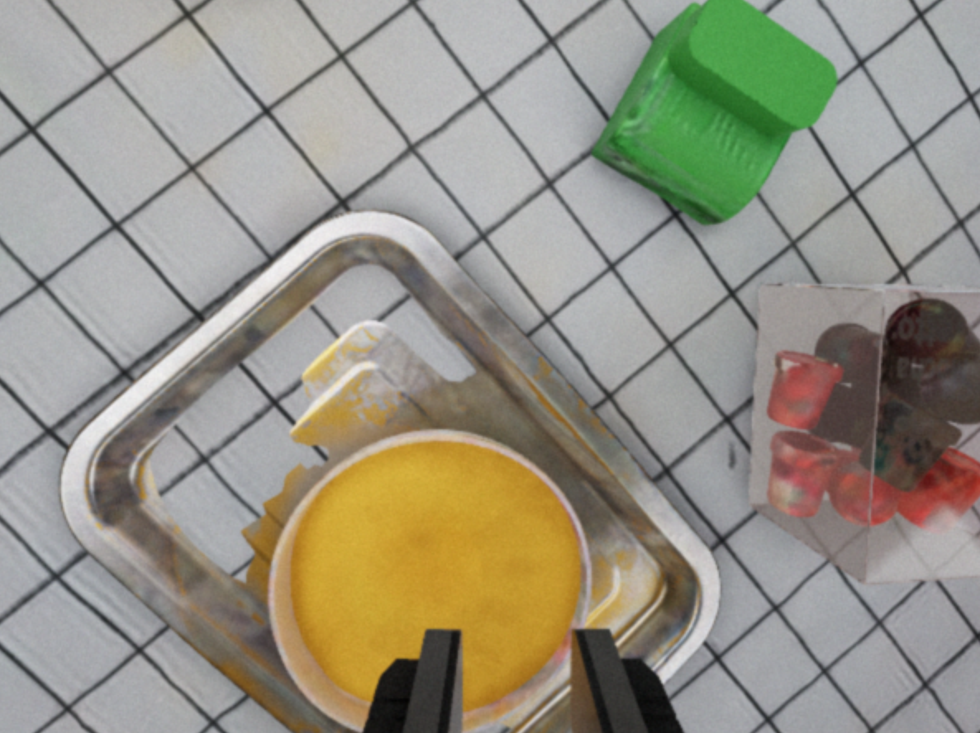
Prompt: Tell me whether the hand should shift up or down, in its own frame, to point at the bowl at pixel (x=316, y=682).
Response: down

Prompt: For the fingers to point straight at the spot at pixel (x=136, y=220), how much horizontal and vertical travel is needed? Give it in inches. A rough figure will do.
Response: left by 6 inches; up by 4 inches

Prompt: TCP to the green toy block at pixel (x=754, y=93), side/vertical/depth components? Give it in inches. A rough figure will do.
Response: right by 4 inches; up by 6 inches; forward by 5 inches

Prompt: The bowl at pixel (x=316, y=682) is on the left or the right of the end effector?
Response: left

